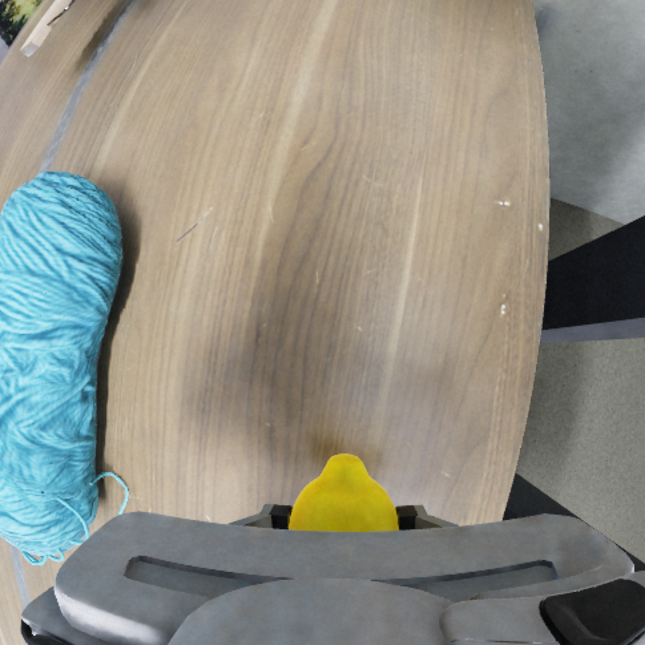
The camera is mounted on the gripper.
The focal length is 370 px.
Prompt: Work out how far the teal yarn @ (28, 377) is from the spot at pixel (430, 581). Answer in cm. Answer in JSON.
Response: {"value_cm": 24.3}

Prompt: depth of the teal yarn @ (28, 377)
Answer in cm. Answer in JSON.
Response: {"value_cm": 18.6}

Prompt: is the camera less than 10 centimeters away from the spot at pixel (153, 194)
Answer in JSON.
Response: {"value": false}

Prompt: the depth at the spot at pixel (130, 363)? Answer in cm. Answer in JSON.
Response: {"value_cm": 26.8}

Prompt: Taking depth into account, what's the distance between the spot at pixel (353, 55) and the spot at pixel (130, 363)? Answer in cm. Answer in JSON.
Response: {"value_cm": 32.2}

